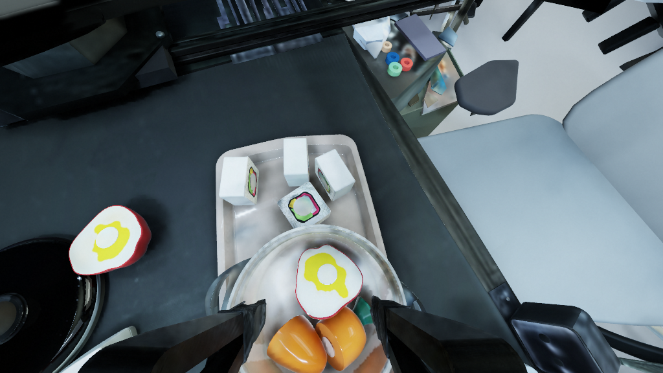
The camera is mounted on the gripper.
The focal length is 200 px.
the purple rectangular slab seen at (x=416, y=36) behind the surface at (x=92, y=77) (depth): 396 millimeters
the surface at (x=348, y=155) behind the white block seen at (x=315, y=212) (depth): 39 millimeters
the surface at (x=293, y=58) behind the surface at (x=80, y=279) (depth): 103 millimeters
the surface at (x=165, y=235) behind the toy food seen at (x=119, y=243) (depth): 28 millimeters
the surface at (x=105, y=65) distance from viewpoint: 210 millimeters
